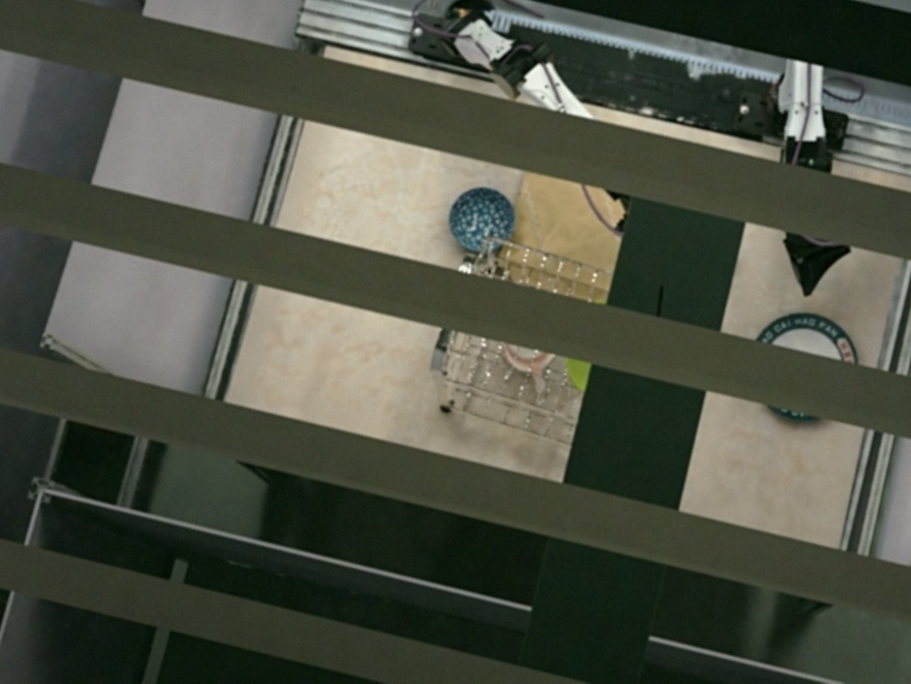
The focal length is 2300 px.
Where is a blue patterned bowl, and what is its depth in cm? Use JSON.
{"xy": [496, 216], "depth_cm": 413.0}
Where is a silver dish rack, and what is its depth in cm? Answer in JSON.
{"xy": [436, 374], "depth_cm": 373.4}
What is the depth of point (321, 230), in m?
4.15
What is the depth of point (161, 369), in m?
3.87
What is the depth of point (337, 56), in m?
4.21
